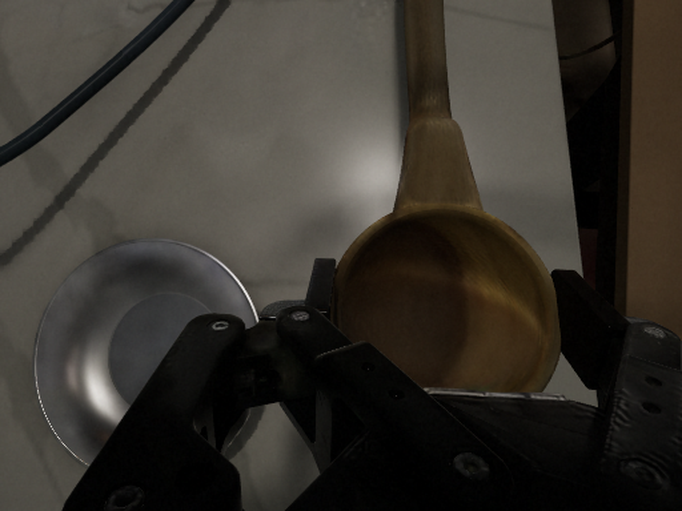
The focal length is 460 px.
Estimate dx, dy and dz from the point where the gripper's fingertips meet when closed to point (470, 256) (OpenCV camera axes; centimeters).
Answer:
(1.3, -0.8, 0.3)

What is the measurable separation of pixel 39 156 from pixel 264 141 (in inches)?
6.15

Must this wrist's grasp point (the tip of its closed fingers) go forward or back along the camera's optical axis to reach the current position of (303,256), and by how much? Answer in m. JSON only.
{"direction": "forward", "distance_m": 0.121}

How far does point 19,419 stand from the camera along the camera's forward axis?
0.294 metres

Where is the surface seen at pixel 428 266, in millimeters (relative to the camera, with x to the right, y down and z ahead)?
(33, 4, 173)

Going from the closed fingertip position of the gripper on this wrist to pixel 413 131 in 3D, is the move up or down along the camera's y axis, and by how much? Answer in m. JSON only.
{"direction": "up", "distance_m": 0.055}

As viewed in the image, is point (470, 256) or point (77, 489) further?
point (470, 256)

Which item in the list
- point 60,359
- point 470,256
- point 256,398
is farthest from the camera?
point 60,359

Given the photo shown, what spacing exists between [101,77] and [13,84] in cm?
10.6

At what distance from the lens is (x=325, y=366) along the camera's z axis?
92mm

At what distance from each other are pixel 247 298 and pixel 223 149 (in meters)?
0.105

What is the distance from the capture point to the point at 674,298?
0.445m

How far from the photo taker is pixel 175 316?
29.1cm

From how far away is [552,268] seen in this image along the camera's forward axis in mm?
273

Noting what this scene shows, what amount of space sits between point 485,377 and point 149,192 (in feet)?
0.795

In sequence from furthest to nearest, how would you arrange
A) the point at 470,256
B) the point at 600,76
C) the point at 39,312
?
the point at 600,76 → the point at 39,312 → the point at 470,256

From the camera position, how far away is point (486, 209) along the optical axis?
281 millimetres

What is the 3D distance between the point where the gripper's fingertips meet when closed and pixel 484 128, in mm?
158

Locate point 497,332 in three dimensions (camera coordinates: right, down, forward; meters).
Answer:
(0.055, 0.027, 0.164)

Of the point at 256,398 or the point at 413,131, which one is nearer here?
the point at 256,398

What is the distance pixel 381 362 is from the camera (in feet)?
0.296

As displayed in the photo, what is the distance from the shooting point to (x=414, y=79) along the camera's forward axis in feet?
0.616

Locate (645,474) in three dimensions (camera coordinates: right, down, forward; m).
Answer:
(0.045, 0.032, 0.069)

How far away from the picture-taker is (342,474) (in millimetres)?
74

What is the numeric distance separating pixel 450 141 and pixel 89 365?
255 mm

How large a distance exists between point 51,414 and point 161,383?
0.232 meters

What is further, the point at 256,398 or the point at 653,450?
the point at 256,398
